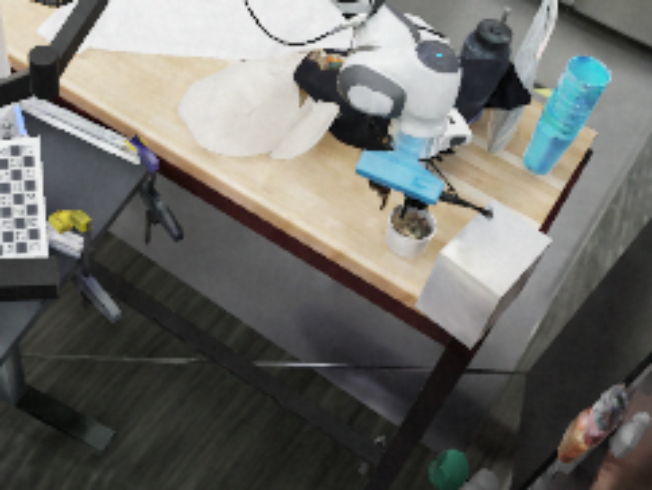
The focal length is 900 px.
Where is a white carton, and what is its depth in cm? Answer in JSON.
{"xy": [462, 284], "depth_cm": 141.3}
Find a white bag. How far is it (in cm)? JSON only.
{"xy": [534, 49], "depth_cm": 161.0}
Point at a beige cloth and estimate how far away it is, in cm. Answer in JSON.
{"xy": [238, 114], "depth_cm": 167.4}
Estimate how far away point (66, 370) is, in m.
2.475
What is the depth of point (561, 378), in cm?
225.6
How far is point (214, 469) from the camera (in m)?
2.358
